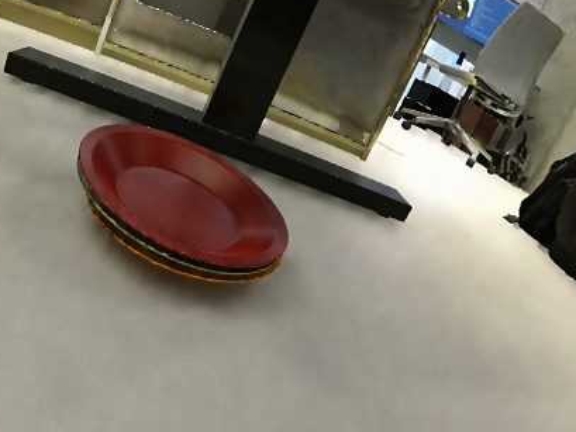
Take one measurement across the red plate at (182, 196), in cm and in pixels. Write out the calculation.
Physical size ≈ 16.9 cm
Edges: (80, 145), (285, 248)
Size in pixels = √((285 - 80)² + (248 - 145)²) = 229 px
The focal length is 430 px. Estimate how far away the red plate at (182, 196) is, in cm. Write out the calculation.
Depth = focal length · physical size / size in pixels = 430 · 16.9 / 229 = 31.7 cm
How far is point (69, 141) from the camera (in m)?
0.404
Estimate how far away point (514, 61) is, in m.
2.209
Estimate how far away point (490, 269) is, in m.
0.602
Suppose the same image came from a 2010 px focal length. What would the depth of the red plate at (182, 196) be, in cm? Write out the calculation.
Depth = focal length · physical size / size in pixels = 2010 · 16.9 / 229 = 148.3 cm
